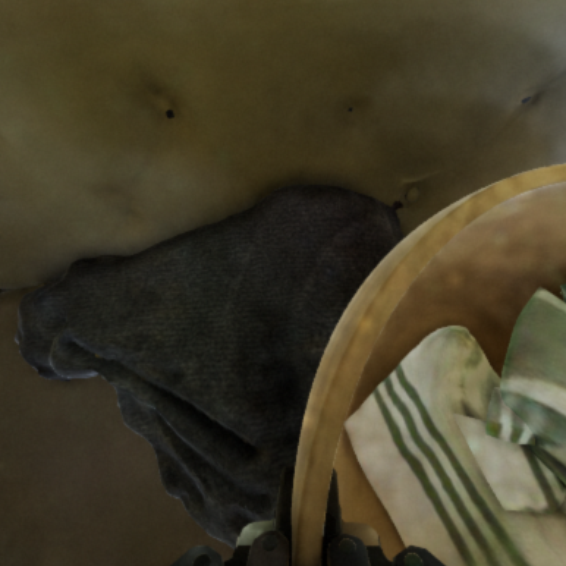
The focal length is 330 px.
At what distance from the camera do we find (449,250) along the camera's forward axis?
20.1 cm

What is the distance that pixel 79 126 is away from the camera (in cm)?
26.6

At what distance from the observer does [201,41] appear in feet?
0.66

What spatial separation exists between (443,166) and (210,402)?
310 millimetres

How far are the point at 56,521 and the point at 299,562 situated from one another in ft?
1.30

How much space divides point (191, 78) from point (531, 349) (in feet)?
0.95

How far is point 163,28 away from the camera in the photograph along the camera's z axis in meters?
0.20

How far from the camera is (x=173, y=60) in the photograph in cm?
21.6

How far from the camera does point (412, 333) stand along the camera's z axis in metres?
0.25

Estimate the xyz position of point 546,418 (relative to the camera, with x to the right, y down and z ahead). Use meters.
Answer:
(0.138, 0.062, 0.177)

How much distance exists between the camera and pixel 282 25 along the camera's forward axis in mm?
190

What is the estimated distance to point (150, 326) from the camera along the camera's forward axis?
0.35 metres

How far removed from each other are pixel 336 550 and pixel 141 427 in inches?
10.69

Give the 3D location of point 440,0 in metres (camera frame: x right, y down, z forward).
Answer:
(0.108, -0.193, 0.173)

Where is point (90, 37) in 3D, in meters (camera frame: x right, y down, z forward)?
(-0.129, -0.173, 0.203)

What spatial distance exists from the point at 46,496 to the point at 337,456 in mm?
355

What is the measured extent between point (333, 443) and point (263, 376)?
219mm

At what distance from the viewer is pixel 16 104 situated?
24.8 cm
